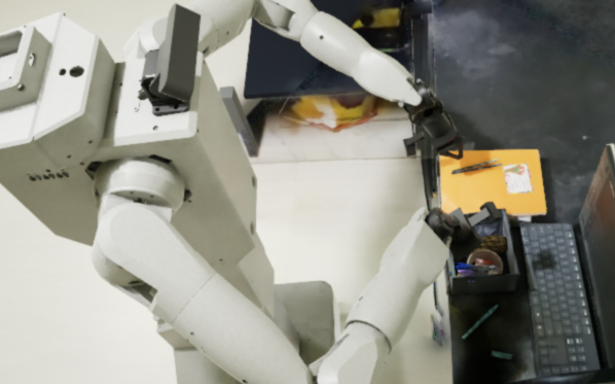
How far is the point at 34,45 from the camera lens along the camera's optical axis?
1.03 metres

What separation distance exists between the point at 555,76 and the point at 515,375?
905 mm

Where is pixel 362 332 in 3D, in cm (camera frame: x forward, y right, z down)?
(113.6, 9.6, 24.3)

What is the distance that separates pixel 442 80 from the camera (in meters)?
1.99

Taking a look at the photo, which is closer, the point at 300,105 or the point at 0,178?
the point at 0,178

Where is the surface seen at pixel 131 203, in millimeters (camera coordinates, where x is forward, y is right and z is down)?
(1088, -293, 19)

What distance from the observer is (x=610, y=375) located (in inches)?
41.07

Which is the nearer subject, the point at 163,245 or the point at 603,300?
the point at 163,245

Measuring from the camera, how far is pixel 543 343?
1522 mm

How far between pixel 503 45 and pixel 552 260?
0.74 metres

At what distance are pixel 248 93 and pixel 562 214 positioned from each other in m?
1.35

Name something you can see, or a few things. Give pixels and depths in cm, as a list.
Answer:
- pen cup (494,257): 163.1 cm
- black keyboard (555,298): 156.9 cm

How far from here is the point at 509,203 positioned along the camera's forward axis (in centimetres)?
167.2

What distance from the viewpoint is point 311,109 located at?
3022 millimetres

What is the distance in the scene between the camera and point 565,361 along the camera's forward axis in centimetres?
149.2

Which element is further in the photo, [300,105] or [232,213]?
[300,105]

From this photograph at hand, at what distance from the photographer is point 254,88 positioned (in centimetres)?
261.4

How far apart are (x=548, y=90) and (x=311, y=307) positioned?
1073 mm
